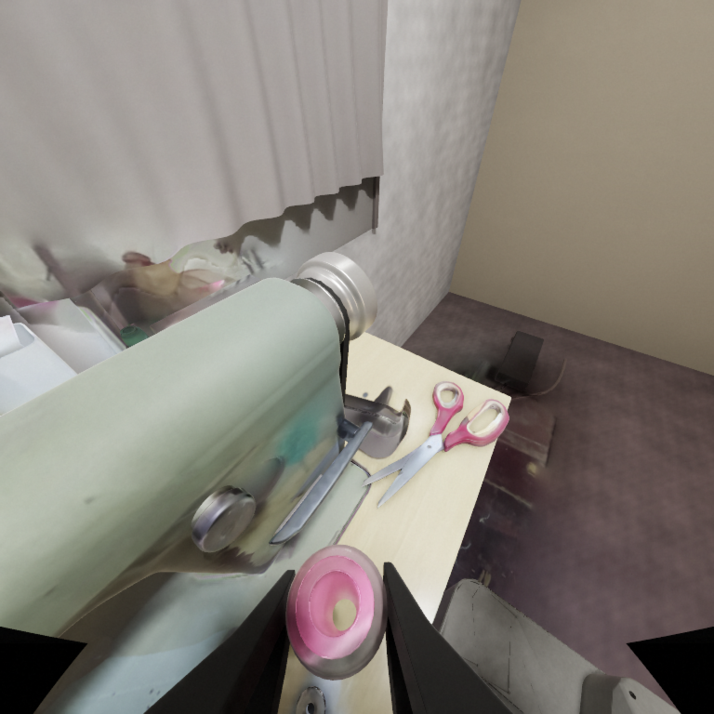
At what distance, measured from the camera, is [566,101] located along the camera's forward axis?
1262 mm

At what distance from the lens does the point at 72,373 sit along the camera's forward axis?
359 mm

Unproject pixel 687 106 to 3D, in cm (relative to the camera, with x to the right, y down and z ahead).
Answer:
(127.1, -96.3, 109.3)

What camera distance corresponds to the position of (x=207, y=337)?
0.545ft

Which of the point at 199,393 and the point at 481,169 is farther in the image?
the point at 481,169

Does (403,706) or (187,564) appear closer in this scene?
(403,706)

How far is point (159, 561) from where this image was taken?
0.490ft

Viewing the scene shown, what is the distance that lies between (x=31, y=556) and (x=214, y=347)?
0.346ft

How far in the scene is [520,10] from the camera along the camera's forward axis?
1190mm

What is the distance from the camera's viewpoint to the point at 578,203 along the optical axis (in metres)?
1.432

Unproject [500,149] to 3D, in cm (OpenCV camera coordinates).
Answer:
(75.0, -108.5, 148.5)

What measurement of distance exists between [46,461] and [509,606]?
3.048ft

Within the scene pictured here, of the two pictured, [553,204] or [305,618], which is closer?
[305,618]

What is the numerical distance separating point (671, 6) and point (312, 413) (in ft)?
6.141

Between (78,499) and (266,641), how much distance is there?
0.329 ft

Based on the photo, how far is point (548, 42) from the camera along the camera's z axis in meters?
1.195

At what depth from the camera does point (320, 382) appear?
21.9 cm
